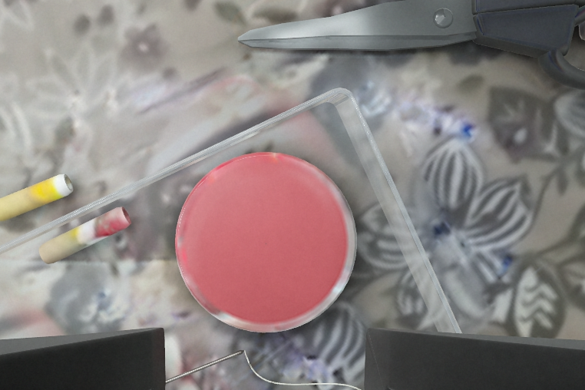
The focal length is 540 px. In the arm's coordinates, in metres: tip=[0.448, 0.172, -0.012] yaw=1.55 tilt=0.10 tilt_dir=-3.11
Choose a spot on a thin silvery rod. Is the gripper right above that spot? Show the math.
Thin silvery rod: at (168, 381)
Where the gripper would land: (258, 315)
Offset right in the image ≈ -0.025 m
Offset up in the image ≈ -0.020 m
Image right, in the arm's axes = (cos(yaw), sin(yaw)) = (cos(1.55), sin(1.55)) = (0.021, 1.000)
Image up, in the arm's axes = (-sin(yaw), cos(yaw)) = (-1.000, 0.021)
Move = offset right × image right + offset up × image up = -0.025 × (0.021, 1.000) + (-0.020) × (-1.000, 0.021) = (0.019, -0.025) m
New position = tip + move = (0.448, 0.172) + (0.019, -0.025) = (0.467, 0.147) m
Distance to move = √(0.019² + (-0.025)²) = 0.031 m
Lined up (within 0.02 m)? 0.031 ≥ 0.02, so no
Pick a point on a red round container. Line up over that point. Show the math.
Red round container: at (300, 237)
Where the gripper would land: (258, 315)
Offset right in the image ≈ 0.011 m
Offset up in the image ≈ 0.020 m
Image right, in the arm's axes = (cos(yaw), sin(yaw)) = (cos(1.55), sin(1.55)) = (0.021, 1.000)
Image up, in the arm's axes = (-sin(yaw), cos(yaw)) = (-1.000, 0.021)
Move = offset right × image right + offset up × image up = 0.011 × (0.021, 1.000) + 0.020 × (-1.000, 0.021) = (-0.020, 0.011) m
New position = tip + move = (0.448, 0.172) + (-0.020, 0.011) = (0.428, 0.183) m
Distance to move = √((-0.020)² + 0.011²) = 0.023 m
Lined up to begin with (within 0.02 m)? 0.023 ≥ 0.02, so no
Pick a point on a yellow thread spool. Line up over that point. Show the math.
Yellow thread spool: at (41, 196)
Where the gripper would land: (258, 315)
Offset right in the image ≈ -0.058 m
Offset up in the image ≈ 0.031 m
Image right, in the arm's axes = (cos(yaw), sin(yaw)) = (cos(1.55), sin(1.55)) = (0.021, 1.000)
Image up, in the arm's axes = (-sin(yaw), cos(yaw)) = (-1.000, 0.021)
Move = offset right × image right + offset up × image up = -0.058 × (0.021, 1.000) + 0.031 × (-1.000, 0.021) = (-0.032, -0.057) m
New position = tip + move = (0.448, 0.172) + (-0.032, -0.057) = (0.416, 0.115) m
Distance to move = √((-0.032)² + (-0.057)²) = 0.065 m
Lined up to begin with (within 0.02 m)? 0.065 ≥ 0.02, so no
